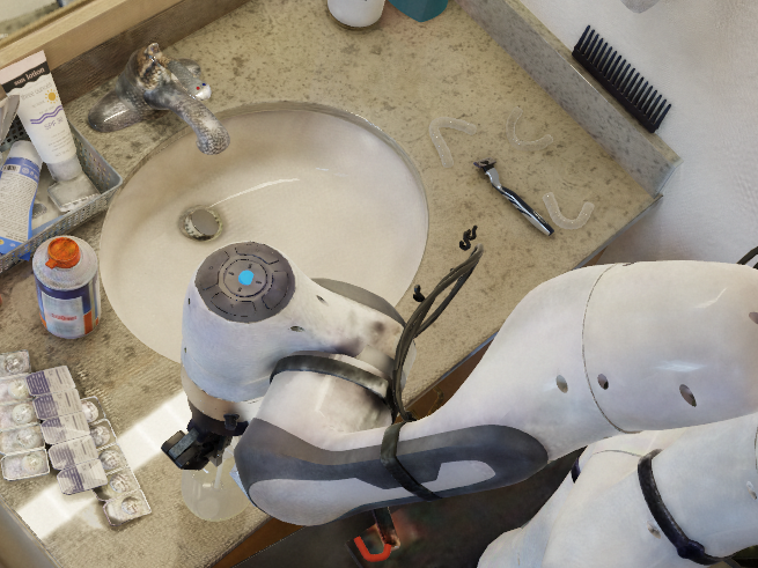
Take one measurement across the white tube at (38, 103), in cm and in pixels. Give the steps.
Real span ≈ 11.9 cm
Endpoints: (18, 61), (65, 159)
Apparent span = √((65 - 18)² + (159 - 61)²) = 109 px
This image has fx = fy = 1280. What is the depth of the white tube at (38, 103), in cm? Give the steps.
Distance from the camera = focal length × real span / apparent span = 1280 × 11.9 / 109 = 139.7 cm
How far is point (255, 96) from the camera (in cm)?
162.4
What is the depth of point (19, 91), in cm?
137.9
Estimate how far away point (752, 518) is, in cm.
94.5
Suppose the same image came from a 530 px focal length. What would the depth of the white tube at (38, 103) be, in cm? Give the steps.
Distance from the camera = focal length × real span / apparent span = 530 × 11.9 / 109 = 57.9 cm
